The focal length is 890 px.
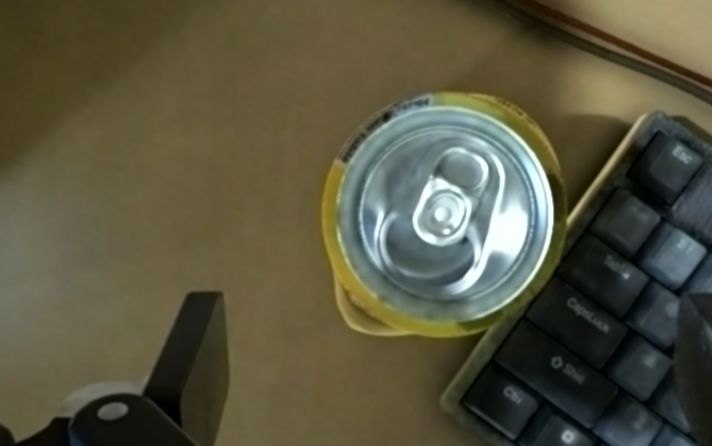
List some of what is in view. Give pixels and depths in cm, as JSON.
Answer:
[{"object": "yellow soda can", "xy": [466, 174], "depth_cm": 22.2}]

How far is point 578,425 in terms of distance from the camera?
12.31 inches

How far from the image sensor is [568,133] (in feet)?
1.103

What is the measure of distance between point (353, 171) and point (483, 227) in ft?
0.117

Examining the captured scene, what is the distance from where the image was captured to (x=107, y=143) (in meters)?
0.345

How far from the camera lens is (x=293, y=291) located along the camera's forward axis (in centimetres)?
34.1

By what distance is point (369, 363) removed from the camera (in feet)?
1.113

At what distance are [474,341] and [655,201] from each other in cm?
8.5

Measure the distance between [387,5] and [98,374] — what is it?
18.0 cm

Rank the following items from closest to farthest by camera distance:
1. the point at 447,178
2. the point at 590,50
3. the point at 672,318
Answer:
the point at 447,178
the point at 672,318
the point at 590,50

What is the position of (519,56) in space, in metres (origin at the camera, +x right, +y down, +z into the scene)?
(0.063, -0.064, 0.337)

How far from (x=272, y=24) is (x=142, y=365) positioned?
14.0cm

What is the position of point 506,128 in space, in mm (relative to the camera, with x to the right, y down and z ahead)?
(37, -23, 217)

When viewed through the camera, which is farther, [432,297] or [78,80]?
[78,80]

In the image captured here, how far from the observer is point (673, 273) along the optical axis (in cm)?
29.8

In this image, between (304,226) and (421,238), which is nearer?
(421,238)

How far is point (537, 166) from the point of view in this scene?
216mm

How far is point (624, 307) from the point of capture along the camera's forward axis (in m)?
0.301
